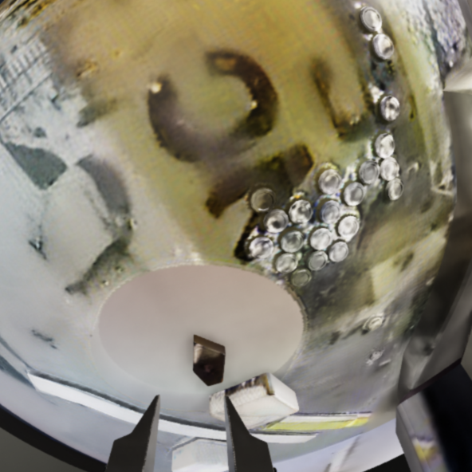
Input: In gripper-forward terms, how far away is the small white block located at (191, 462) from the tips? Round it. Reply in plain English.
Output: The gripper's remaining advance to be level with the small white block located at (191, 462) is 5 cm.
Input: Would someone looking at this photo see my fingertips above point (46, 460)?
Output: Yes.
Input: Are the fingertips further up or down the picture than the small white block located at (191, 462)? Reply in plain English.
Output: In the picture, the fingertips appear further up.
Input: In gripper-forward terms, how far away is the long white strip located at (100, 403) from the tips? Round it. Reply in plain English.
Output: The gripper's remaining advance to be level with the long white strip located at (100, 403) is 5 cm.
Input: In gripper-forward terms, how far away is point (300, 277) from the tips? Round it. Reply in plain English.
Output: The gripper's remaining advance to be level with point (300, 277) is 2 cm.
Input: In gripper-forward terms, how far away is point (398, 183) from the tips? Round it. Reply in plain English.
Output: The gripper's remaining advance to be level with point (398, 183) is 1 cm.
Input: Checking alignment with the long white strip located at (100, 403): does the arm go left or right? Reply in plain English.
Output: To grasp the long white strip located at (100, 403), the jaws have to slide left.
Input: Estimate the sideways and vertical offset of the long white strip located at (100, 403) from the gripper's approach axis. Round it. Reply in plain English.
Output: The in-plane displacement from the gripper axis to the long white strip located at (100, 403) amounts to 7 cm to the left and 7 cm down.
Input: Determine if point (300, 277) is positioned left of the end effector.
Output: no
